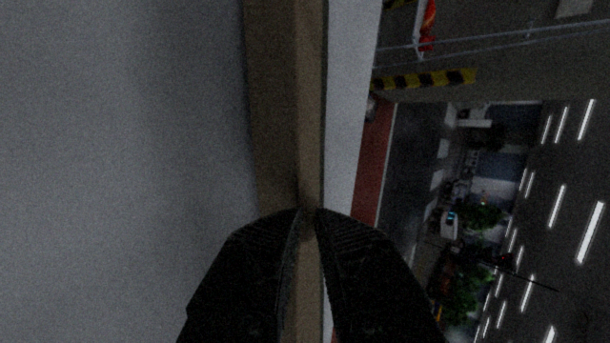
I want to know how far the snack bag at <430, 18> is from the camera. I need it in inches. Return JSON. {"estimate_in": 53.3}
Can you measure the spot at pixel <584, 30> to the snack bag at <430, 18> in inches? Return JSON. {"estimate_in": 29.7}
What's the z-distance of the spot at pixel <126, 84> from the camera in inches? Return JSON. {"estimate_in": 4.5}
Estimate how far the spot at pixel <431, 37> lies from the spot at pixel <484, 55> in the physical scene. I need it in inches. Return JSON. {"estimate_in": 14.2}
From where the camera is, is the spot at pixel <176, 104> the more distant one compared to the spot at pixel <431, 37>? Return JSON. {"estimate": false}
Compare the depth of the spot at pixel <484, 55> and the spot at pixel <267, 23>; which is closer to the camera? Return JSON. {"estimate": "spot at pixel <267, 23>"}
